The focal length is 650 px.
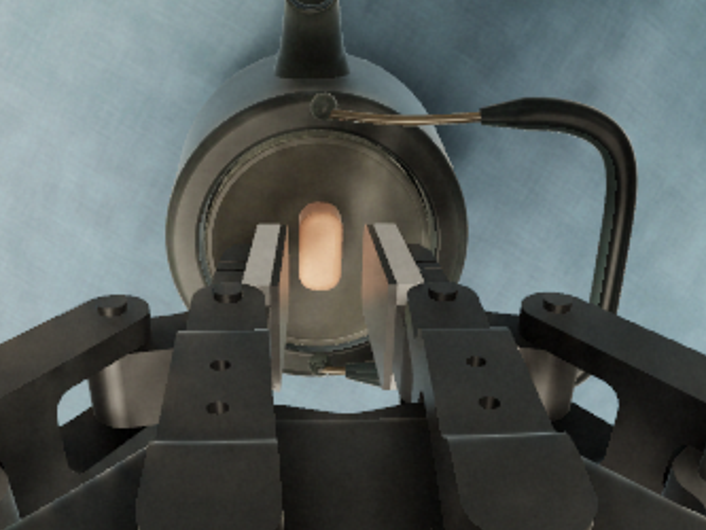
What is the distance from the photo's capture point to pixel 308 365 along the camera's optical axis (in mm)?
175

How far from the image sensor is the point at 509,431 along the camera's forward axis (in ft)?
0.21

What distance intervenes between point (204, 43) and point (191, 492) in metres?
0.18

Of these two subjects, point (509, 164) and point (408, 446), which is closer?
point (408, 446)

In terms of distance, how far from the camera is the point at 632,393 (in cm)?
8.6

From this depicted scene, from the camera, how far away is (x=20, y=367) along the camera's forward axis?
0.261 ft

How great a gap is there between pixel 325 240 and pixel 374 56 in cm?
8.5

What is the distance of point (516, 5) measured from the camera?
0.21 m

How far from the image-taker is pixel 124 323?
0.309 feet

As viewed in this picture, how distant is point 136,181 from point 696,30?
220 mm

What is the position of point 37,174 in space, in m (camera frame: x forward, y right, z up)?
(0.218, -0.116, 0.031)

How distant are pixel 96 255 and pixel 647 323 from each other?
0.23 m

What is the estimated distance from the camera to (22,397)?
7.6 centimetres

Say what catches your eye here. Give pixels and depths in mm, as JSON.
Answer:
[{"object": "black teapot", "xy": [210, 149], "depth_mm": 152}]

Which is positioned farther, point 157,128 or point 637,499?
point 157,128

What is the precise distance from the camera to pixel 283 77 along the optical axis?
0.17 m

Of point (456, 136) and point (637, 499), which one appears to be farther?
point (456, 136)

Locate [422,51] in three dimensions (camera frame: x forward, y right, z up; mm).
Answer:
(213, 25, 72)
